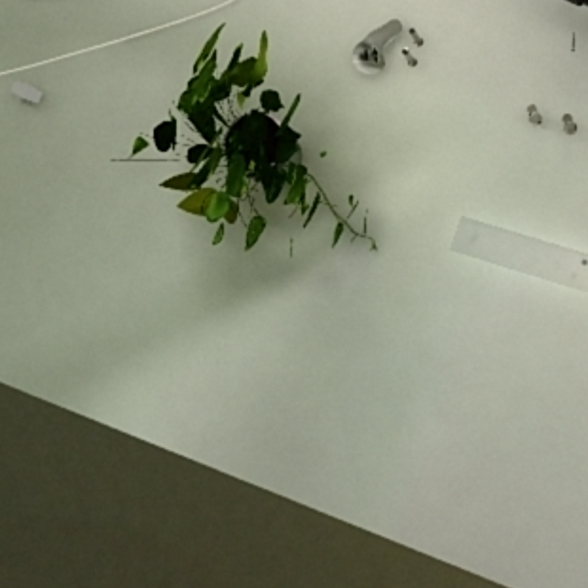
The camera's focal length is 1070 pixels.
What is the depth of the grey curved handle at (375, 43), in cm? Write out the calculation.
Actual size ≈ 11.3 cm
Endpoints: (361, 71), (386, 23)
Size in the image = √((386 - 361)² + (71 - 23)²) = 54 px
Distance = focal length · actual size / size in the image = 1070 · 11.3 / 54 = 223.9 cm
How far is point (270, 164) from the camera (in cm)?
208.8
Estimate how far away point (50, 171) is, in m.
2.335
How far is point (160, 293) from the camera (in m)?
2.211
